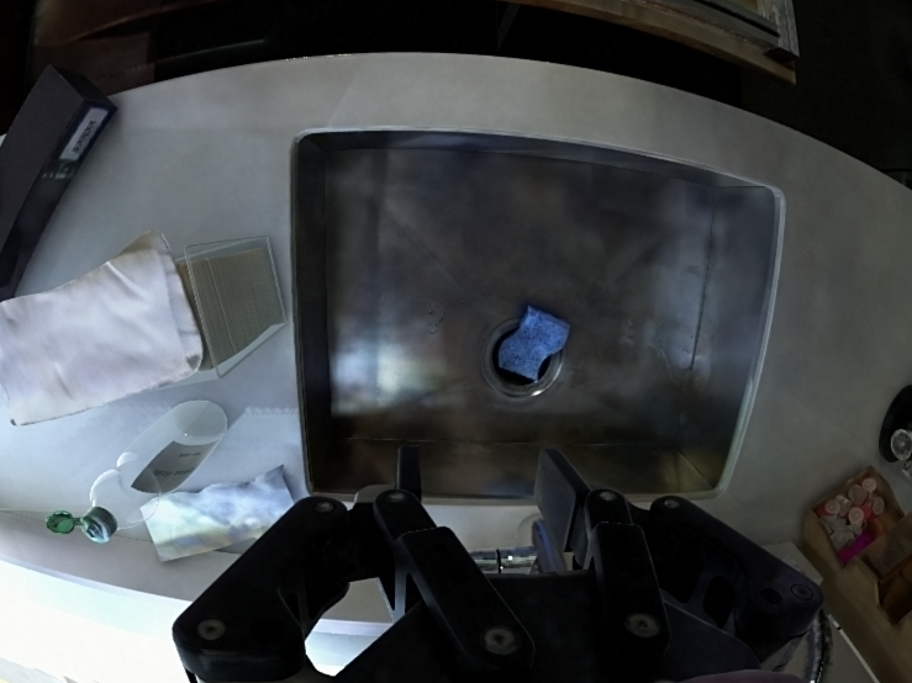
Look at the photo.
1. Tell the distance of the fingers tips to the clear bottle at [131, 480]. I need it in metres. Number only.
0.314
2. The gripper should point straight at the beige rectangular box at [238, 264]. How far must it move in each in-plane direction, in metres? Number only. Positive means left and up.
+0.163, +0.078
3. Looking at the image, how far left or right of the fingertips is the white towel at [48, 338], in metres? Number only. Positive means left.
+0.311
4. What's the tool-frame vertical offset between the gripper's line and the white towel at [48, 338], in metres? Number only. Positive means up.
+0.036
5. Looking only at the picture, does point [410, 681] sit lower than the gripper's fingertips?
yes
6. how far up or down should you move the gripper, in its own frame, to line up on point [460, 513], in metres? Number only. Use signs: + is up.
-0.218
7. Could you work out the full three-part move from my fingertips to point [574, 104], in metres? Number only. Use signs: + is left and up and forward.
-0.144, +0.246, +0.289
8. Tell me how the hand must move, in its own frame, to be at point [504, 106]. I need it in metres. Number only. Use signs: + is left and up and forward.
-0.072, +0.235, +0.293
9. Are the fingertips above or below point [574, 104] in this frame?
below
